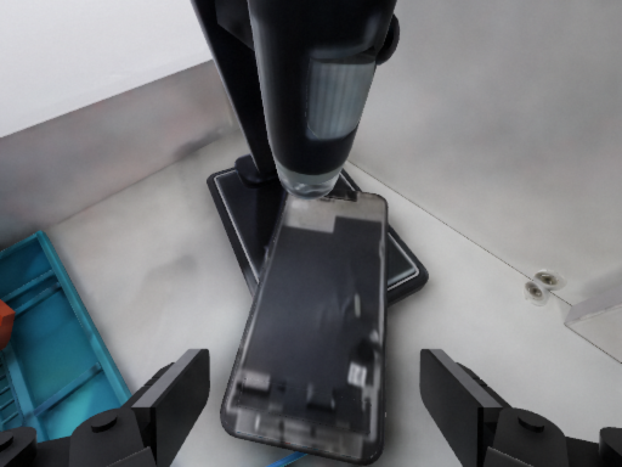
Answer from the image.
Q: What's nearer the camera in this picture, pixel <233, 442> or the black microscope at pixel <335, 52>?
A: The black microscope at pixel <335, 52>
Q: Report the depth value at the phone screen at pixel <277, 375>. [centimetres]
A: Around 12.1 cm
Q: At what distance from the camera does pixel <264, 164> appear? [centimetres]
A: Around 17.3 cm
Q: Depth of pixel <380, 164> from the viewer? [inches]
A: Around 7.8 in
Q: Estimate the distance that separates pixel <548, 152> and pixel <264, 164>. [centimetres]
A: Around 14.7 cm
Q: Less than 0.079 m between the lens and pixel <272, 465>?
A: No
